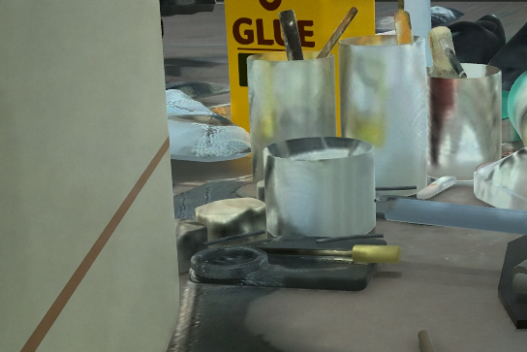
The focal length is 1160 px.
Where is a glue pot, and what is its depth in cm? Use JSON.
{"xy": [282, 106], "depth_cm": 97.3}
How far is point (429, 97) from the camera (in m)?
1.009
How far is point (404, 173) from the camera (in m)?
0.969
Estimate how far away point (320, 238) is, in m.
0.841
